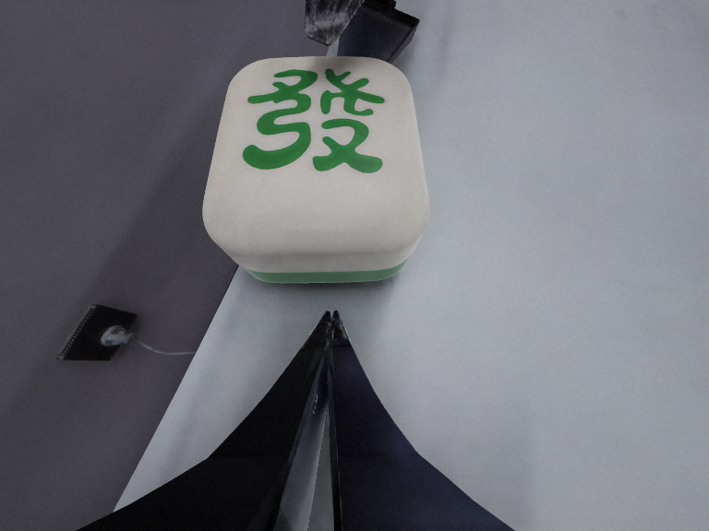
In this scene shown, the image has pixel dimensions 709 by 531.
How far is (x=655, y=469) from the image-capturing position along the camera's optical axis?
0.363 ft

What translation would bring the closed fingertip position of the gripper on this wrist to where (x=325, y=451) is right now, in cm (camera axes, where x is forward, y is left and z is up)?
(0.1, 0.4, -5.7)

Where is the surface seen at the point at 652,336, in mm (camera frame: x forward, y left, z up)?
(131, -152, -36)

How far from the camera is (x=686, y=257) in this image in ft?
0.48

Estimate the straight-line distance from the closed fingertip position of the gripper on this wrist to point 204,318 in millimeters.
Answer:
714

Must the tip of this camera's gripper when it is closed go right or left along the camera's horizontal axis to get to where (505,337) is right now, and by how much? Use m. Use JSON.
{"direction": "right", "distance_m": 0.085}

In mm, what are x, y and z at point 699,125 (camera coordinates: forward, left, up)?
(185, -249, 101)

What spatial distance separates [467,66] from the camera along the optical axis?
205mm

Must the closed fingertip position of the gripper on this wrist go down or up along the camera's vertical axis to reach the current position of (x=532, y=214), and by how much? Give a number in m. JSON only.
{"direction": "up", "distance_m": 0.054}

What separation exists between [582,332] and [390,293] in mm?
99

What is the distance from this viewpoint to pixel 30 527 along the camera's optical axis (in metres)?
0.40

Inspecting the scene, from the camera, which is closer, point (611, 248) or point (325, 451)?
point (325, 451)

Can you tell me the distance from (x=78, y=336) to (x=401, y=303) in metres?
0.51

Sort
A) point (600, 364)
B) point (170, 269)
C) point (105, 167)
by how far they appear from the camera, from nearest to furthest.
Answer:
point (600, 364) < point (105, 167) < point (170, 269)

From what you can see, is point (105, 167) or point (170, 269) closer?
point (105, 167)

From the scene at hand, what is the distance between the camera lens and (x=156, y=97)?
41.3 centimetres

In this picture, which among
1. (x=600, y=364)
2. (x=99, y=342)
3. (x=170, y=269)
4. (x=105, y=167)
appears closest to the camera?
(x=600, y=364)

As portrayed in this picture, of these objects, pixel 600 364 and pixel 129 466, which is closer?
pixel 600 364

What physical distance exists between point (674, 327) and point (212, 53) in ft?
2.37

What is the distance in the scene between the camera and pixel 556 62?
0.21m

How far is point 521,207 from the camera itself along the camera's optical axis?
15.8cm

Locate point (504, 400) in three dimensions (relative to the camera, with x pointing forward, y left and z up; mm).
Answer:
(119, -70, -63)

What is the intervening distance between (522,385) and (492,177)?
12.2 centimetres

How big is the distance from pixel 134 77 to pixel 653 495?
637mm

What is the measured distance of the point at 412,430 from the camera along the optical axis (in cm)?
11.4

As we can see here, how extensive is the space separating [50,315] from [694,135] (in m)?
0.69

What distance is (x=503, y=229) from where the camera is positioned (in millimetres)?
152
